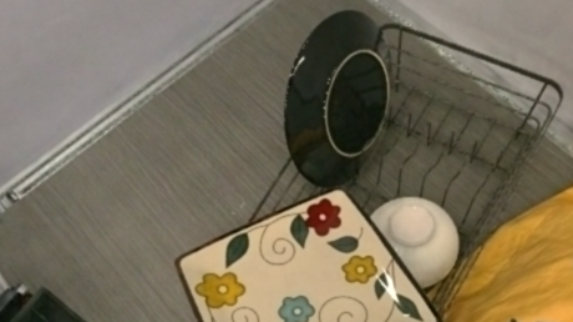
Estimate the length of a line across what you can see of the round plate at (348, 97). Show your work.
Real size ~ 21.7 cm
Opposite edges: (299, 171), (373, 20)
Size in pixels = sqrt((373 - 299)**2 + (171 - 20)**2) = 168 px
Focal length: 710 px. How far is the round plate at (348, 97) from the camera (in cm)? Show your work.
Distance = focal length * real size / size in pixels = 710 * 21.7 / 168 = 91.7 cm
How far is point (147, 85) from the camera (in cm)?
118.9
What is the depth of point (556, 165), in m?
0.943
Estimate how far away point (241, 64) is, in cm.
111.2
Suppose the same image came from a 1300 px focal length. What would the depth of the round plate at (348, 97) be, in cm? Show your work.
Distance = focal length * real size / size in pixels = 1300 * 21.7 / 168 = 167.9 cm
